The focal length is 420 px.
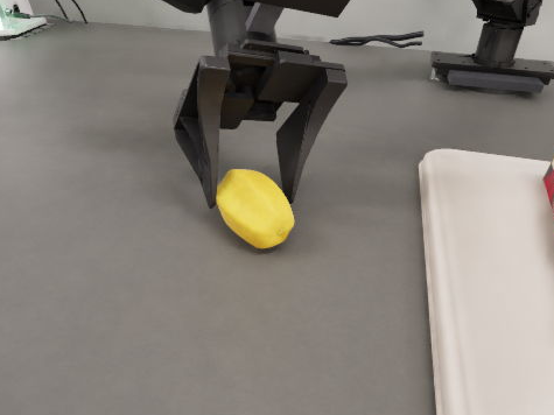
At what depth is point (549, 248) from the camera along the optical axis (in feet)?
1.085

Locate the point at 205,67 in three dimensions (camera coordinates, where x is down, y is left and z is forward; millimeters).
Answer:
(-96, 49, 289)

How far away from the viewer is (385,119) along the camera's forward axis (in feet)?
1.959

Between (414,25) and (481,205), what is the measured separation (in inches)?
26.05

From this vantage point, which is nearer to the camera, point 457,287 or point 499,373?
point 499,373

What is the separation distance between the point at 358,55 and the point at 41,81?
60.0 centimetres

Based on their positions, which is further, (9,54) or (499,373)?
(9,54)

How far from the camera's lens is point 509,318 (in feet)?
0.878

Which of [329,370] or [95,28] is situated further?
[95,28]

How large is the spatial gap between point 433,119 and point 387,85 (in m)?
0.151

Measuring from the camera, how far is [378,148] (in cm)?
51.7

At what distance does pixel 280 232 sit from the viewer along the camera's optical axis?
0.333 m

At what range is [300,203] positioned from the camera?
40.9cm

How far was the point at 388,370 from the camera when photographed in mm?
254

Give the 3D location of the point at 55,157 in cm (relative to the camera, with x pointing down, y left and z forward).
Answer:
(-5.5, 25.0, 47.0)

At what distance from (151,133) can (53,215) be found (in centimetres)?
18.9

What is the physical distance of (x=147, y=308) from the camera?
290 mm
